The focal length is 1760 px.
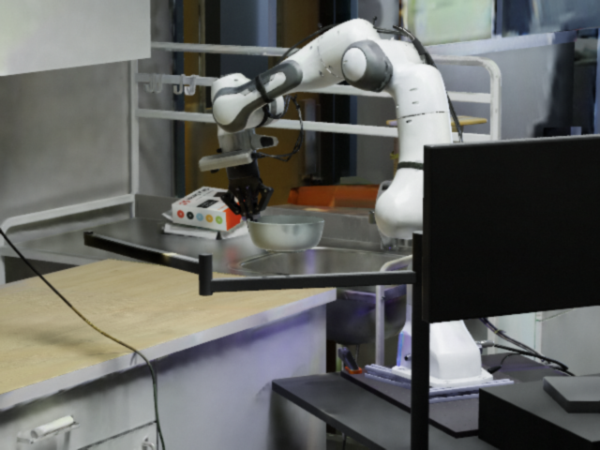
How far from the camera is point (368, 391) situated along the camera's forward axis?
11.930 ft

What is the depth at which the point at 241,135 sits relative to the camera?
399.1 cm

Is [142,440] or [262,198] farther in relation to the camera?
[262,198]

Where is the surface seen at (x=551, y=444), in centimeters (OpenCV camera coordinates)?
(43.7, 38.2, 306.4)

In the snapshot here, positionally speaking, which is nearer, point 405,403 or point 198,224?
point 405,403

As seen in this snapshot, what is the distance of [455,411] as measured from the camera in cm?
344.5

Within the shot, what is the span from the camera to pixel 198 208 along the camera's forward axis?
4511 mm

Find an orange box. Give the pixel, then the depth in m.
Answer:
(358, 201), 5.389 m

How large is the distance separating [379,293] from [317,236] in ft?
0.774

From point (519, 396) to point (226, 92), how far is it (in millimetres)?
1046

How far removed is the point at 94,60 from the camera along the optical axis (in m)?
4.220

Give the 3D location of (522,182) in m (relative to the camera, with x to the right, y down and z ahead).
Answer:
(0.377, -0.072, 2.985)

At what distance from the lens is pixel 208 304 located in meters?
3.716

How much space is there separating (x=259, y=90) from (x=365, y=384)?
2.236ft

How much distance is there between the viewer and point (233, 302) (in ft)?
12.249

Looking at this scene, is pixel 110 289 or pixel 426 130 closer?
pixel 426 130

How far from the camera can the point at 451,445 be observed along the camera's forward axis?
10.696ft

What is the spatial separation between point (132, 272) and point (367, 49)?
84.0 cm

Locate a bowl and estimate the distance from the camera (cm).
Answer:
[288, 228], 392.8 cm
